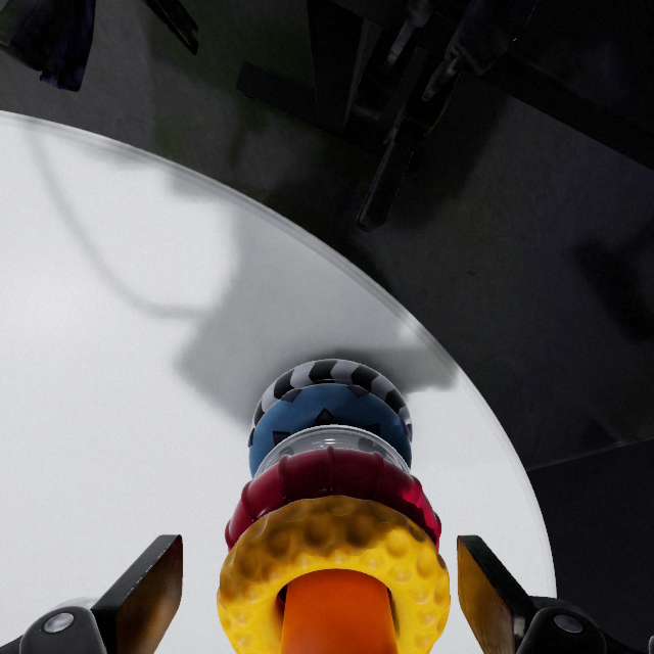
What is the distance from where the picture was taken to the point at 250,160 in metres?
1.19

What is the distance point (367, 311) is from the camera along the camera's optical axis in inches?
9.47

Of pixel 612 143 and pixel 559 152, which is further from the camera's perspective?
pixel 559 152

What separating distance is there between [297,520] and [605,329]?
61.86 inches

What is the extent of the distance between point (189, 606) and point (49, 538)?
123 millimetres

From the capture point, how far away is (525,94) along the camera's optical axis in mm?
219

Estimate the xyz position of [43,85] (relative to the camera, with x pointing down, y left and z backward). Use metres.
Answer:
(-0.721, 0.846, -1.130)

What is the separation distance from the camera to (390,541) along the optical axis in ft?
0.42

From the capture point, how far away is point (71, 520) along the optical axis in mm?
289

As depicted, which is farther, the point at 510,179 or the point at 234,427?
the point at 510,179

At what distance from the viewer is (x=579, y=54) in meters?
0.19

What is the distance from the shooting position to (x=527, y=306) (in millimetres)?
1319

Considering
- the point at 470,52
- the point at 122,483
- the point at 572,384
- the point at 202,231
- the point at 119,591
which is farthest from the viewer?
the point at 572,384

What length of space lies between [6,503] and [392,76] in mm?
407

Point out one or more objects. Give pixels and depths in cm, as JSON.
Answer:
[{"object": "orange ring", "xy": [261, 612], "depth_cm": 13.3}]

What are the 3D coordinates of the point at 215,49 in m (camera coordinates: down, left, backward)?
(-0.806, 0.325, -1.101)

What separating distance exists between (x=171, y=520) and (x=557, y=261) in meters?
1.38

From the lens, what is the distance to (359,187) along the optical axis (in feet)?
3.96
